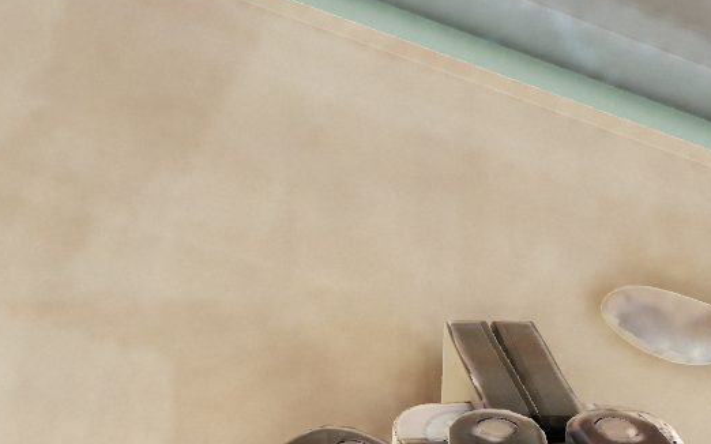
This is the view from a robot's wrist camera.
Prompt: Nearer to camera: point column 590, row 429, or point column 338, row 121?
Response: point column 590, row 429

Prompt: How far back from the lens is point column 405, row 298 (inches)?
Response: 7.3 inches

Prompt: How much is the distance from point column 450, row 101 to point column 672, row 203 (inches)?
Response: 2.1 inches

